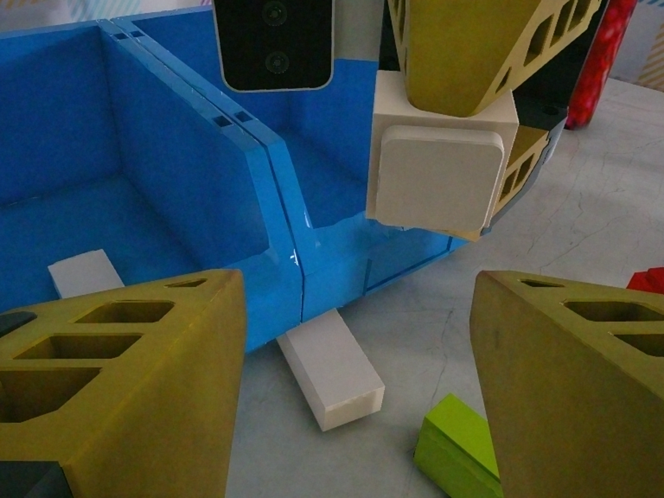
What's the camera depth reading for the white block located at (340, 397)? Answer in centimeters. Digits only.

25.7

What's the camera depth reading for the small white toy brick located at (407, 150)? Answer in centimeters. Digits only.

12.2

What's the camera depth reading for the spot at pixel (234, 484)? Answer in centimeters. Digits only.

24.7

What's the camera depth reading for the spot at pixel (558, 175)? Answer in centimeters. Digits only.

47.4

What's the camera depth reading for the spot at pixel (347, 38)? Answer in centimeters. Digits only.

22.4

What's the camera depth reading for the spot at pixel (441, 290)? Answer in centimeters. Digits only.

35.4

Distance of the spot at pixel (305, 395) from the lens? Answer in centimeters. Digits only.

27.7

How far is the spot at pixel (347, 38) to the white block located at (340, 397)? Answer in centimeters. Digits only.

15.7

